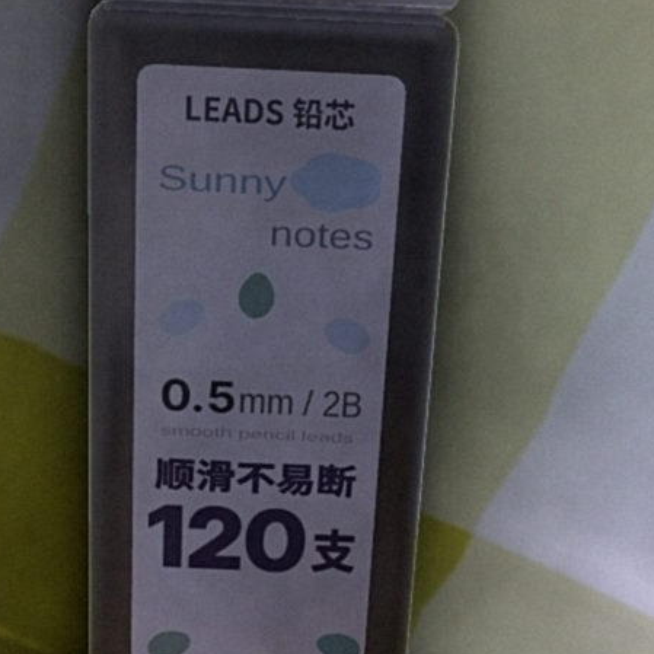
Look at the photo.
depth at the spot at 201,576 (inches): 3.2
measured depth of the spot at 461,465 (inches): 3.7
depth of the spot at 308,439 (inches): 3.1
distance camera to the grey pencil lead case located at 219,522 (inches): 3.2
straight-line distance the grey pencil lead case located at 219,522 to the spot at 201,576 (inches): 0.2
